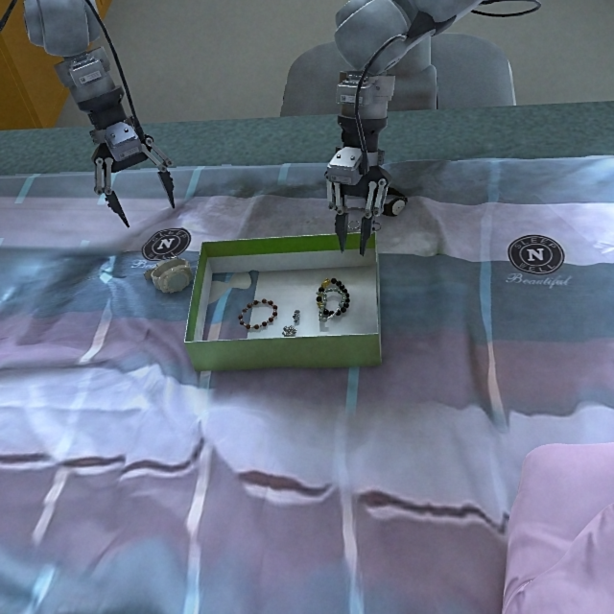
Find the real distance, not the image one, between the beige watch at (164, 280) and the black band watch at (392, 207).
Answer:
39 cm
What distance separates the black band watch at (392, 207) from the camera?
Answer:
133 cm
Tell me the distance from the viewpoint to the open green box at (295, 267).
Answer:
128 cm
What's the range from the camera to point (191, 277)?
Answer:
129 cm
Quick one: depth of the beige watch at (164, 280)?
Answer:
126 cm
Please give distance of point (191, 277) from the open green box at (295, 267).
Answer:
17 cm
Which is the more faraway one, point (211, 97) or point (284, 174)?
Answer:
point (211, 97)
